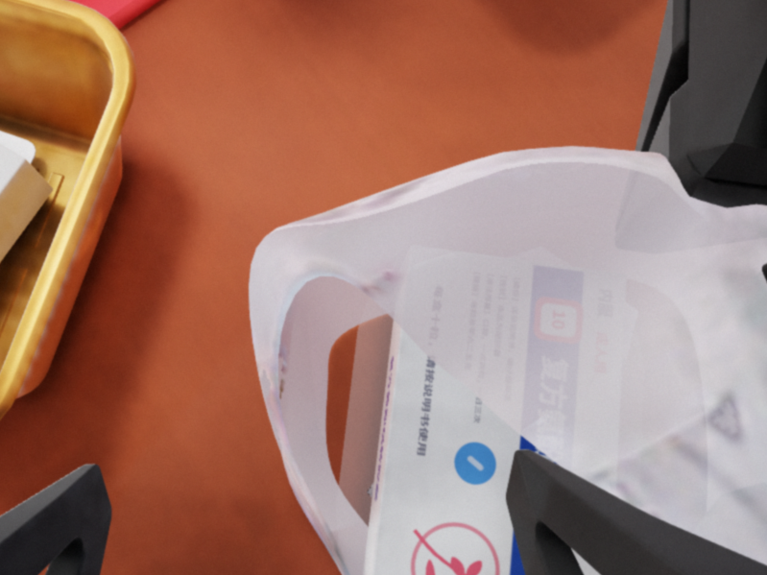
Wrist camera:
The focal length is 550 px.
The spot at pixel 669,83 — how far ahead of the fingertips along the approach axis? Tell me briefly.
Around 0.038 m to go.

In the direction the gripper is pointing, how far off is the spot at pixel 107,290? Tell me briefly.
0.102 m more.

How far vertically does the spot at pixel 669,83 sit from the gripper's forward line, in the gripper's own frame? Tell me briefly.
Jog 0.072 m up.

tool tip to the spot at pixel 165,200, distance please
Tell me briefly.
Around 0.138 m to the spot at pixel 165,200.

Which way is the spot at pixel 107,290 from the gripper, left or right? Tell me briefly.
Hmm, left.

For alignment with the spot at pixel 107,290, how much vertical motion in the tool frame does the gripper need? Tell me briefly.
Just 0.001 m up.

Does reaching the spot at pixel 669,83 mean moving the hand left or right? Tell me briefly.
Right, I think.

